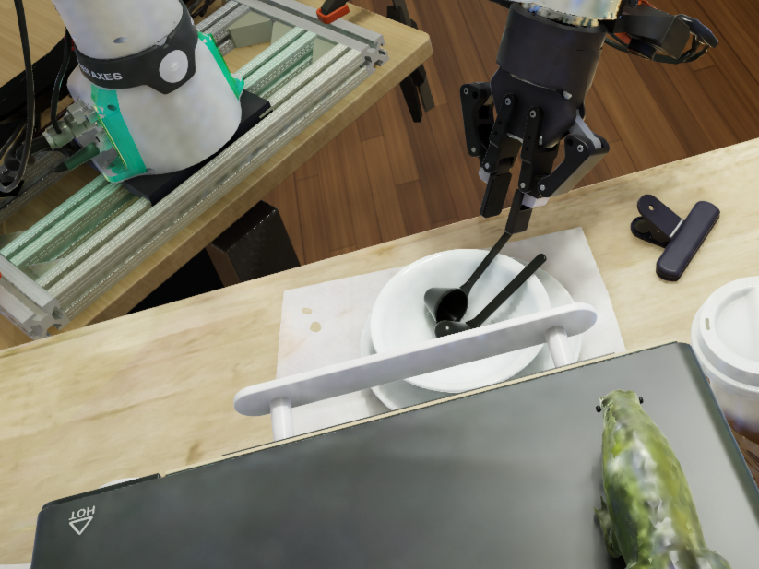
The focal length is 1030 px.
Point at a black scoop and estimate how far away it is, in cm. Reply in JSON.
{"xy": [450, 307], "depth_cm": 82.3}
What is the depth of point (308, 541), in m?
0.496
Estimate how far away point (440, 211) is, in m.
2.231
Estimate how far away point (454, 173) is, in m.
2.312
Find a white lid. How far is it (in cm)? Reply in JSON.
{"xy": [745, 346], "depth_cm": 63.1}
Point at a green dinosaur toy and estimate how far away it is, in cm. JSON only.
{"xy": [661, 522], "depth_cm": 41.0}
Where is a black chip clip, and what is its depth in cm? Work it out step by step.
Position in the image: (677, 234)
Edges: (637, 208), (698, 248)
Apparent size = √((698 - 637)² + (248 - 208)²) = 73 px
Physical size ≈ 5.9 cm
Depth = focal length × physical size / apparent size = 1030 × 5.9 / 73 = 83.2 cm
